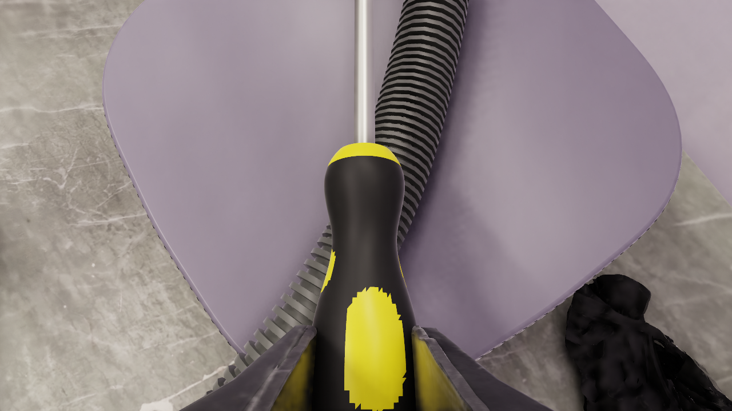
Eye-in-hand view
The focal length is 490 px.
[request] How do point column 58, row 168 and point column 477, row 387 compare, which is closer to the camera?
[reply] point column 477, row 387
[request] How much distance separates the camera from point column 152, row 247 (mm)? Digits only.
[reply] 487
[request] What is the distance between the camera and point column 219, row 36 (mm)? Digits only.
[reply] 207
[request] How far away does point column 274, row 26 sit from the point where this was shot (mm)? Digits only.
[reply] 209
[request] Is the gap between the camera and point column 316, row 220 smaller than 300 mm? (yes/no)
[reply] yes
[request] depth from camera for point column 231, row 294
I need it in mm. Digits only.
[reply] 173
